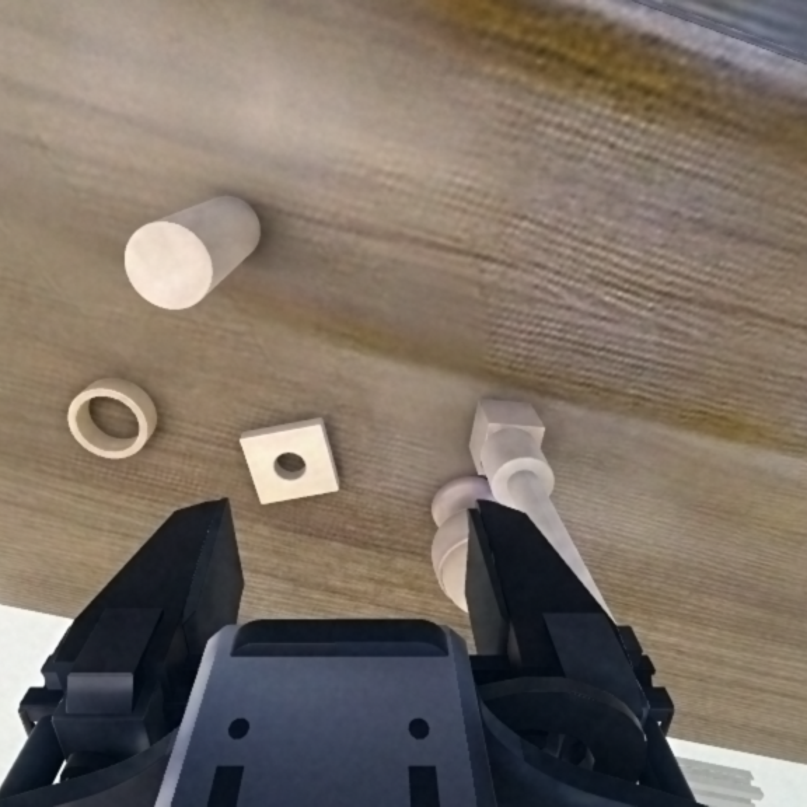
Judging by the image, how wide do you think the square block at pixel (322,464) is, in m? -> around 0.046 m
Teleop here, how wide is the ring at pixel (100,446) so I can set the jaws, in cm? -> around 4.0 cm
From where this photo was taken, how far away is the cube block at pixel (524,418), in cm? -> around 29.0 cm
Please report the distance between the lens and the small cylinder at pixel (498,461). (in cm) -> around 26.3 cm
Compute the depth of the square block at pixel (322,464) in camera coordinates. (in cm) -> around 31.5 cm
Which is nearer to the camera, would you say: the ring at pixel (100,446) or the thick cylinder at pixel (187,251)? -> the thick cylinder
